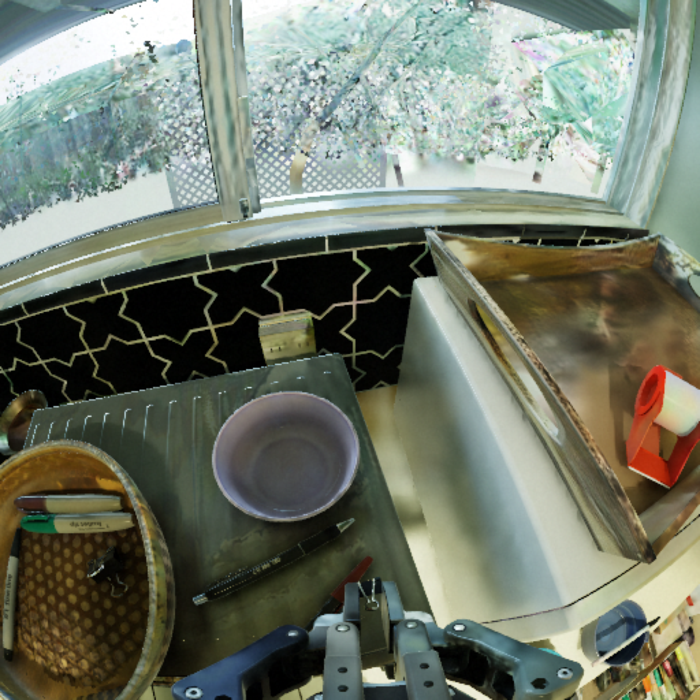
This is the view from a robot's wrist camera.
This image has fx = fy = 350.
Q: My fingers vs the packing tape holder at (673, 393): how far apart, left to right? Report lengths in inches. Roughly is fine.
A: Right 10 in
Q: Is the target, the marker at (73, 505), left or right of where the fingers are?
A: Left
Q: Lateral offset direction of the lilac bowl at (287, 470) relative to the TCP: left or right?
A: Left
